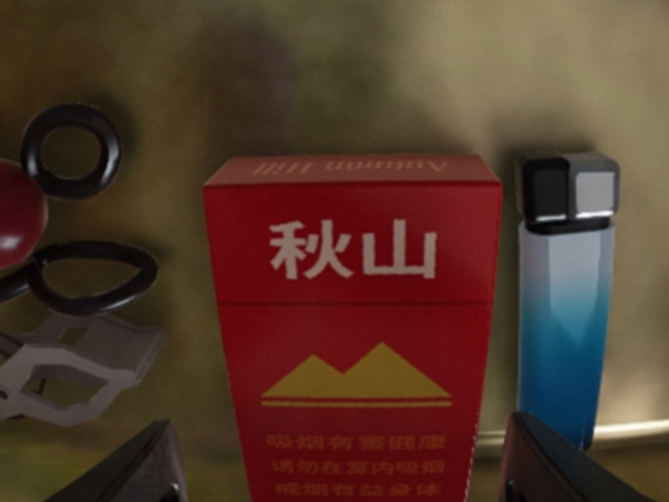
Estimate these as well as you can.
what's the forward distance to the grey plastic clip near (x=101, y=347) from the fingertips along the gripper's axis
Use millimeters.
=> Approximately 35mm
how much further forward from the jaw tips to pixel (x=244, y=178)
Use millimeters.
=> Approximately 29mm
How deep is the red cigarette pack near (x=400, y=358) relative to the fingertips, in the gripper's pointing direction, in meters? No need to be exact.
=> Approximately 0.02m
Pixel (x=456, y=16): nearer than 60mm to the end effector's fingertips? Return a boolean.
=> False
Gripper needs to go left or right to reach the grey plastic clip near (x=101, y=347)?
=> Left
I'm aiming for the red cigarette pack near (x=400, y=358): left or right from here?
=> Right
